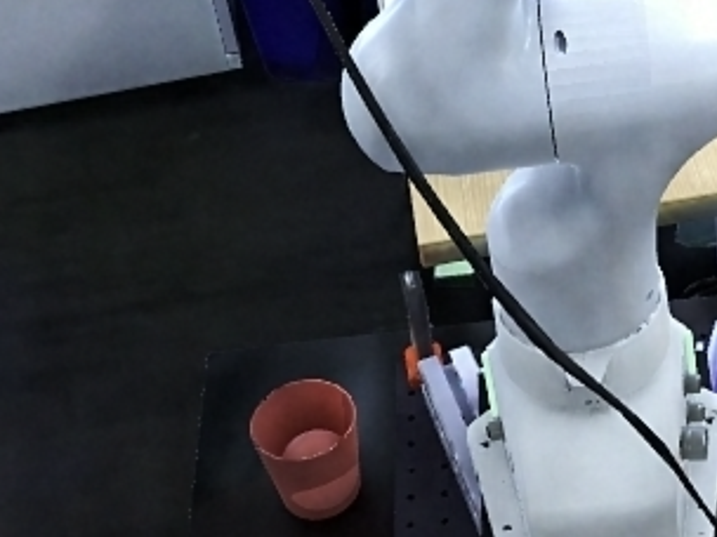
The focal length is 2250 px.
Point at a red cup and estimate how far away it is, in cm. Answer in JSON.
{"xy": [270, 434], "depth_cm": 165.9}
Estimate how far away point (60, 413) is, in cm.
272.9
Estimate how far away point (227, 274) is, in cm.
289.5
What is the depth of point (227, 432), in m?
1.74
